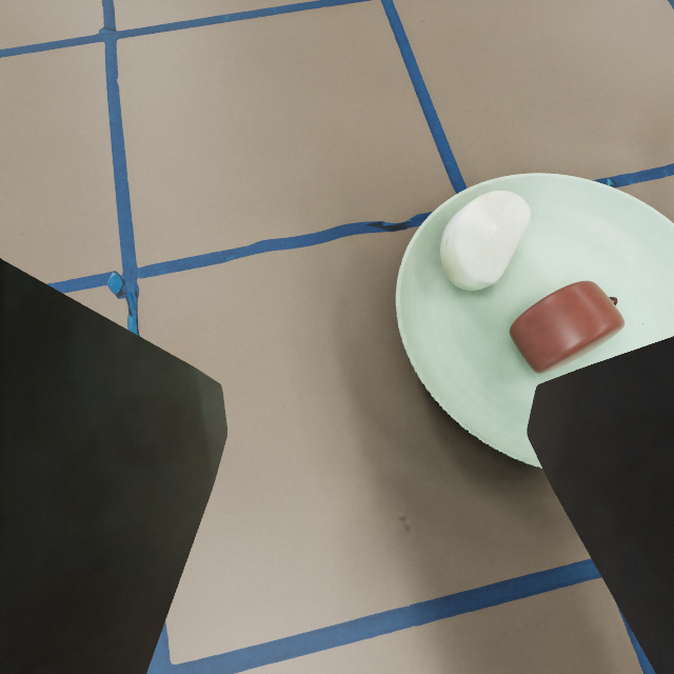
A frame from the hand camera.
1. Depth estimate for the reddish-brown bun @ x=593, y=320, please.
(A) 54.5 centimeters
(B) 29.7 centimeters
(B)
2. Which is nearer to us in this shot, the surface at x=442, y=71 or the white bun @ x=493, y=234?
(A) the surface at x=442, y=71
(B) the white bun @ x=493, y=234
(B)
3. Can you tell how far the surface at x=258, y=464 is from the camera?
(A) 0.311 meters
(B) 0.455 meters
(A)
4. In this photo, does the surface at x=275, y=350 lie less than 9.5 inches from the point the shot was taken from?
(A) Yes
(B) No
(B)
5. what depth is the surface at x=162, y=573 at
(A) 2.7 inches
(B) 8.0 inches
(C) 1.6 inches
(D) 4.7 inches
(A)
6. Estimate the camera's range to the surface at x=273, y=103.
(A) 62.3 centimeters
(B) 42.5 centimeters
(B)
